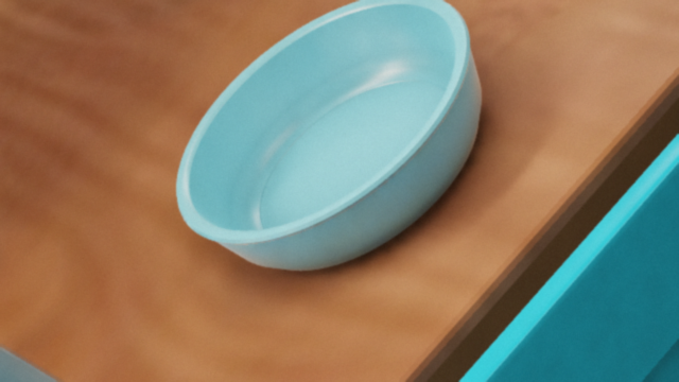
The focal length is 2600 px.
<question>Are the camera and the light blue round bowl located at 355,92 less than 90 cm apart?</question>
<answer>Yes</answer>
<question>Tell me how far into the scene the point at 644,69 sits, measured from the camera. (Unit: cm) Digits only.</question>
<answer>53.1</answer>
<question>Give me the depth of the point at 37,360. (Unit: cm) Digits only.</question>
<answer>57.9</answer>
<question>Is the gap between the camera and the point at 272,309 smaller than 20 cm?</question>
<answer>No</answer>
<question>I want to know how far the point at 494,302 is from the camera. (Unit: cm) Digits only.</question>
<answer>50.9</answer>
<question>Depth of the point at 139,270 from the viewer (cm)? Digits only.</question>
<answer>58.2</answer>
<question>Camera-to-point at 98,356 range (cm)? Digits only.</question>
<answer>56.7</answer>
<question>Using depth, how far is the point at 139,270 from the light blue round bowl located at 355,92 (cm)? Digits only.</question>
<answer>6.3</answer>
